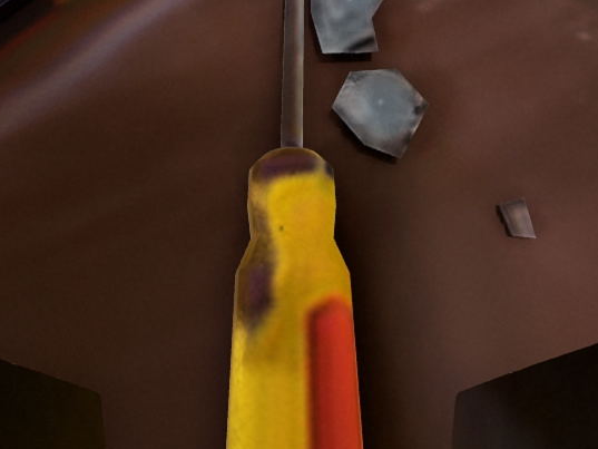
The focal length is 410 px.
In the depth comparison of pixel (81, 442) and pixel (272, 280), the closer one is pixel (81, 442).
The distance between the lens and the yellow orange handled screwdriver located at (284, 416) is 7.9 centimetres.
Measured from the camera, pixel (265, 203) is 9.7 centimetres away.
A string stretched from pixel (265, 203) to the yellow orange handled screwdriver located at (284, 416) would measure 4.6 centimetres.
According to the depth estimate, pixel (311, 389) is 8.1 centimetres from the camera.
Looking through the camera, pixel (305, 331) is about 8.4 centimetres away.
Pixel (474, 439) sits 6.4 centimetres from the camera.
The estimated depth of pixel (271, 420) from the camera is 7.9 centimetres.
